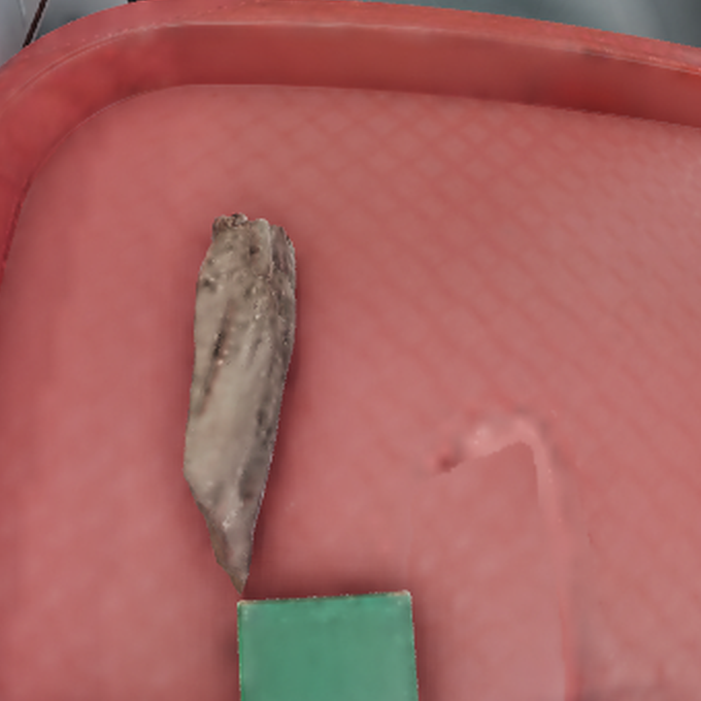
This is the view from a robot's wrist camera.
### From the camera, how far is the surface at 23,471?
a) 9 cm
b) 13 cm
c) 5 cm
b

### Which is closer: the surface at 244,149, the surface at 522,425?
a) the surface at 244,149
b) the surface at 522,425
b

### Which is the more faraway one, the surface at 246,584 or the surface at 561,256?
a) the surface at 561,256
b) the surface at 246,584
a

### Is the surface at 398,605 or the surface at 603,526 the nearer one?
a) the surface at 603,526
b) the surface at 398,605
b

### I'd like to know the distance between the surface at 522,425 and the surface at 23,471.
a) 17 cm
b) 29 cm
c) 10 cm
c

